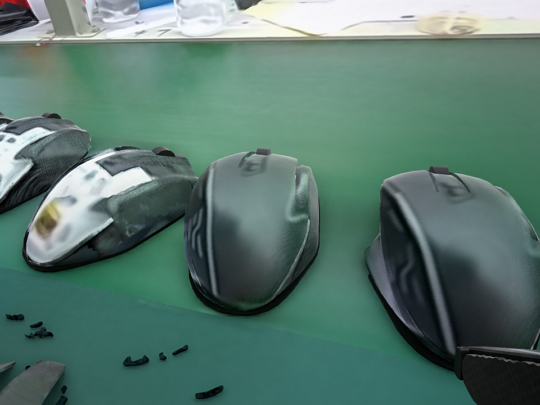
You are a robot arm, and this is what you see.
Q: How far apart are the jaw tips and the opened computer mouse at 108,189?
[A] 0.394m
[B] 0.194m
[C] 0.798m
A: [B]
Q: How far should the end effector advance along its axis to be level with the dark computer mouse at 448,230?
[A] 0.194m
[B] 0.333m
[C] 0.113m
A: [C]
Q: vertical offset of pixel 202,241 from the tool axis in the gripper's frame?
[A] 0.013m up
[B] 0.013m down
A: [B]
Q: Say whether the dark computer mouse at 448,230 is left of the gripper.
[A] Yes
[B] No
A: [B]
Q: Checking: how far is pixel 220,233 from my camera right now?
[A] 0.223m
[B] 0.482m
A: [A]
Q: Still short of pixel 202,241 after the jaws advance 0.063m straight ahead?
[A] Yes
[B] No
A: [A]
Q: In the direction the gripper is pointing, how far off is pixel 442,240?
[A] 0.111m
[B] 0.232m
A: [A]
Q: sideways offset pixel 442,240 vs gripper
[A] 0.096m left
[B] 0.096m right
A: [B]
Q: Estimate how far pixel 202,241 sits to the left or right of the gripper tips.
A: 0.006m left.
